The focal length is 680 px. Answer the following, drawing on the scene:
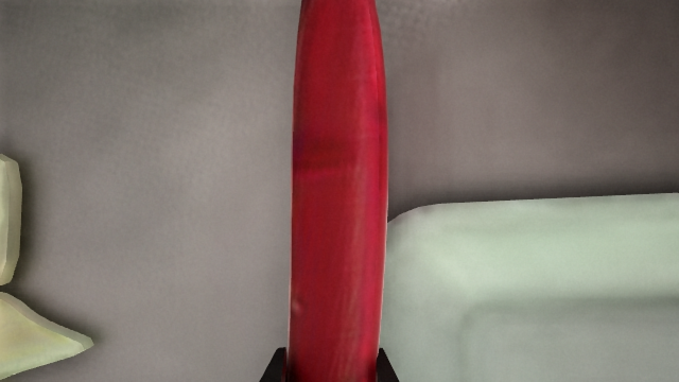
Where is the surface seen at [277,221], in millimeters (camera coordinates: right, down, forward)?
(-17, 8, 185)

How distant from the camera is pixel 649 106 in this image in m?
0.169

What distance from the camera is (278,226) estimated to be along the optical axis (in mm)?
185

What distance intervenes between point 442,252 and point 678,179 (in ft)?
0.208

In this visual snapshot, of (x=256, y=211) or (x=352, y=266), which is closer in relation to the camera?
(x=352, y=266)

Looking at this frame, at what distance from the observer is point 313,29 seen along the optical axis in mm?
128

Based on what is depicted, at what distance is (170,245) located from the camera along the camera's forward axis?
19.1 centimetres

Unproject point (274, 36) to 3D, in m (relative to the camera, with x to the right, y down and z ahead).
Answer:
(-0.018, -0.042, 0.183)

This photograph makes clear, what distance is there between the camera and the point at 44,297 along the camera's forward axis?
198mm

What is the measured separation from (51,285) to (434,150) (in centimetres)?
11.7

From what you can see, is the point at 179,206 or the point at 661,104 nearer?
the point at 661,104

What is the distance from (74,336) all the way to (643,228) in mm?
152

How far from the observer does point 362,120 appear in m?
0.127

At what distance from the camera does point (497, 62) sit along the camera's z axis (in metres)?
0.174

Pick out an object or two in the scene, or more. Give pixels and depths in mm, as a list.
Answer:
- red handled knife [340,44]: 127 mm

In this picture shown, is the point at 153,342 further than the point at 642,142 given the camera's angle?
Yes

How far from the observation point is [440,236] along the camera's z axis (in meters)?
0.157

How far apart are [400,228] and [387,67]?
0.154 ft
